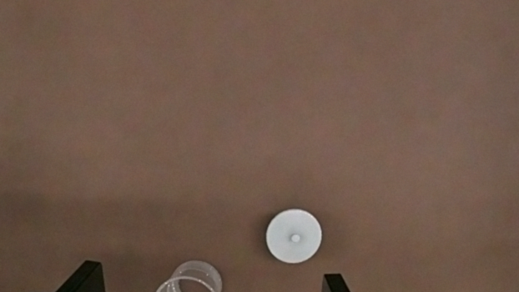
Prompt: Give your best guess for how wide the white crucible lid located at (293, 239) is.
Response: To grasp the white crucible lid located at (293, 239), the gripper must open about 5.1 centimeters.

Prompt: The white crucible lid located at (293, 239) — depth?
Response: The depth of the white crucible lid located at (293, 239) is 33.6 centimeters.

